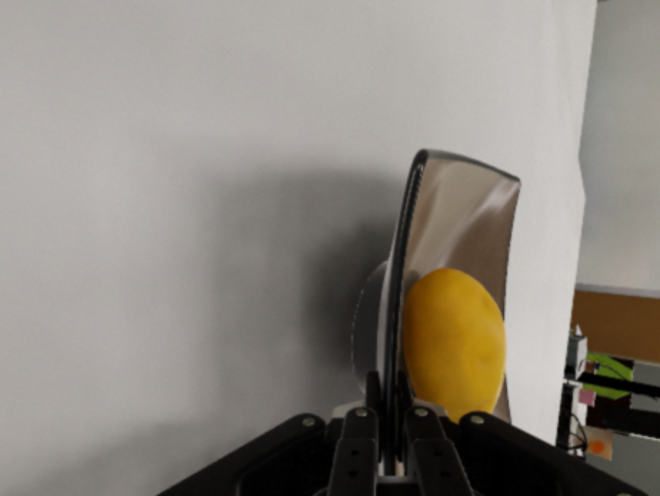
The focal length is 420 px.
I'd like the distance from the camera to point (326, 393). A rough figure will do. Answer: 0.25 meters
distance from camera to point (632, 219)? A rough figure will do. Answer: 1.33 meters
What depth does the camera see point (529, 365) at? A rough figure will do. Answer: 0.69 meters
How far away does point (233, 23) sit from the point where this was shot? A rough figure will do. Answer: 0.18 meters
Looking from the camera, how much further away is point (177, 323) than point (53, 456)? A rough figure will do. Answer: 0.03 meters
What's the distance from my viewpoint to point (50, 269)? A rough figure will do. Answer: 0.14 meters
